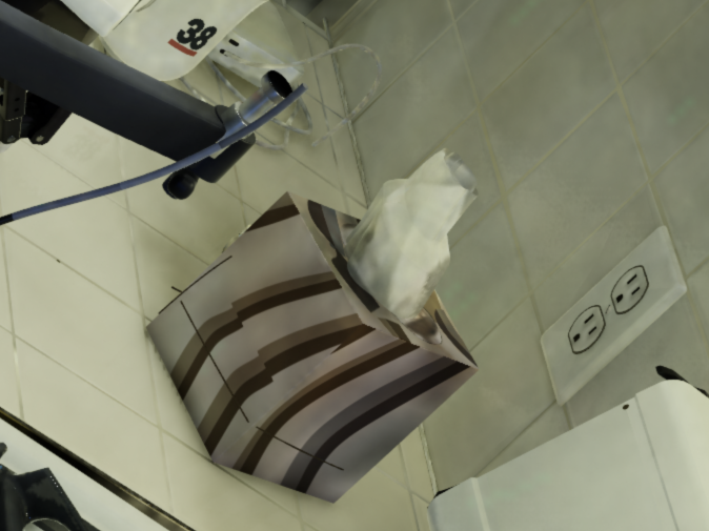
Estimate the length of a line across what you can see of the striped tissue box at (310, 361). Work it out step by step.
Physical span ≈ 15.6 cm
Edge pixels: (216, 258), (391, 449)
Span in the image = √((391 - 216)² + (449 - 258)²) = 259 px
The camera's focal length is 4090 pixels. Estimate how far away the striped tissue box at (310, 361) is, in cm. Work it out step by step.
Depth = focal length · physical span / span in the image = 4090 · 15.6 / 259 = 246.3 cm
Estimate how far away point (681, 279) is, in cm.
250.0
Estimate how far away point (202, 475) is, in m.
2.365
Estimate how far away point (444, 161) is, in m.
2.375
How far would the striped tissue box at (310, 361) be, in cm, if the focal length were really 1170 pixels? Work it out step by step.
Depth = focal length · physical span / span in the image = 1170 · 15.6 / 259 = 70.5 cm
